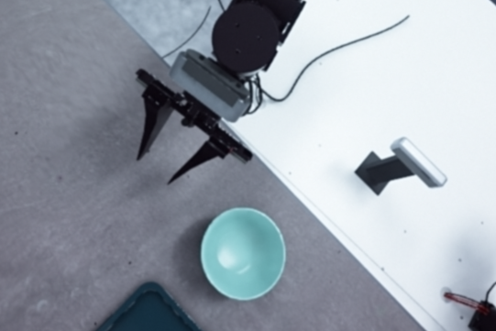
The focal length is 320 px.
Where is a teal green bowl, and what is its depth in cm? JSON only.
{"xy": [254, 256], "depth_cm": 48.8}
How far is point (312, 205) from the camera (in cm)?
54.3
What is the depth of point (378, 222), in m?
0.554
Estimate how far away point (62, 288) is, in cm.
43.5
